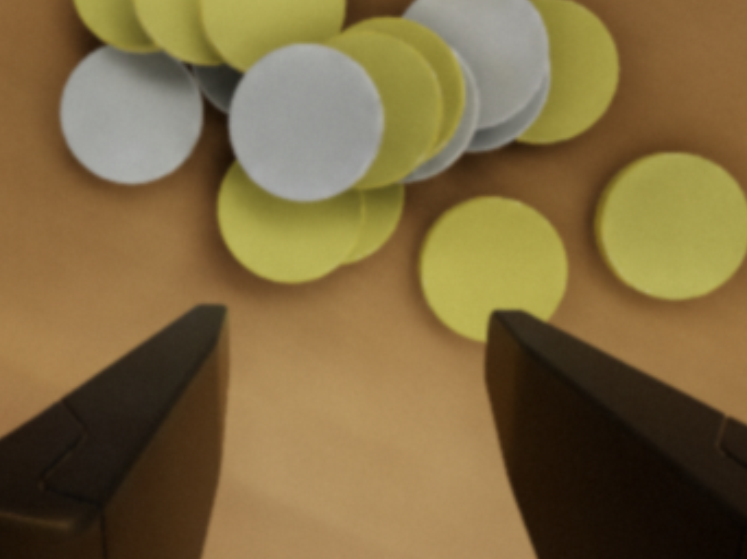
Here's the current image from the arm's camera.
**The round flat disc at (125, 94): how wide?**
That'd be about 28 mm.

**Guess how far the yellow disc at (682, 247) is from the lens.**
Maybe 154 mm.

